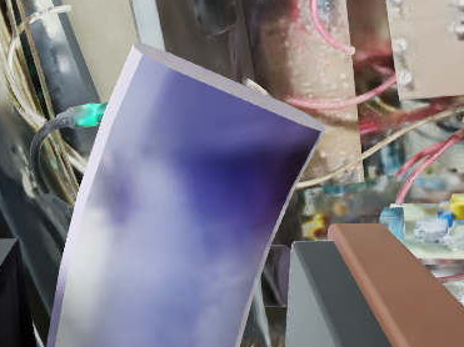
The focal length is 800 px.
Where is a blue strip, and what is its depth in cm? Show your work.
Position in the image: (180, 245)
Edges: (55, 293), (241, 342)
Apparent size = √((241 − 55)² + (342 − 293)²) = 192 px
True size ≈ 1.4 cm
Distance = focal length × true size ÷ apparent size = 800 × 1.4 ÷ 192 = 5.8 cm
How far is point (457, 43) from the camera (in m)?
0.32
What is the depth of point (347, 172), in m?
0.41
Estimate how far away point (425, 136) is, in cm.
42.1
